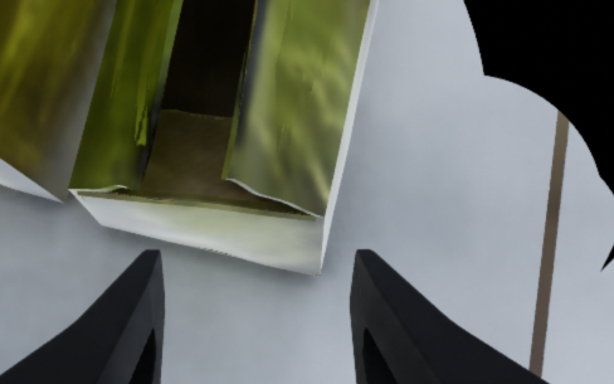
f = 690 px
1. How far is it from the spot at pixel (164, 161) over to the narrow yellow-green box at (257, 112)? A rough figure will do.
4 centimeters.
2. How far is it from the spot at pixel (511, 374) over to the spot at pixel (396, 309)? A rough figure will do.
2 centimeters.
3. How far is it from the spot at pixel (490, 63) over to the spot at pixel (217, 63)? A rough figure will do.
30 centimeters.
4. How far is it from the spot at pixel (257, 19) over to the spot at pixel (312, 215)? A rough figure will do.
6 centimeters.
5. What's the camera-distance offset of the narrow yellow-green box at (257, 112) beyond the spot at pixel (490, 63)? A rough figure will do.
17 centimeters.
